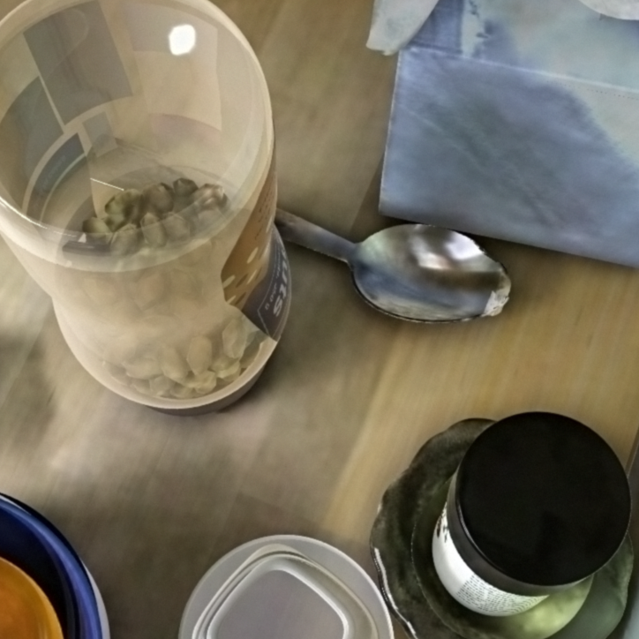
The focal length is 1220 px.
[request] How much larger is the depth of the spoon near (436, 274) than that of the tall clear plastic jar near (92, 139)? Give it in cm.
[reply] Something like 18.7 centimetres.
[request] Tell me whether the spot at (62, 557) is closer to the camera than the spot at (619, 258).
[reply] Yes.
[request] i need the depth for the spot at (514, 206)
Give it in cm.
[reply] Around 46.8 centimetres.
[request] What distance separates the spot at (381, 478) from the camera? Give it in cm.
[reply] Approximately 47.0 centimetres.
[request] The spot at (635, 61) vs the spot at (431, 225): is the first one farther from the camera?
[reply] No.
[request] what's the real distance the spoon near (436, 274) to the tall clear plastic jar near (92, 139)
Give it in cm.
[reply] Close to 21.5 centimetres.
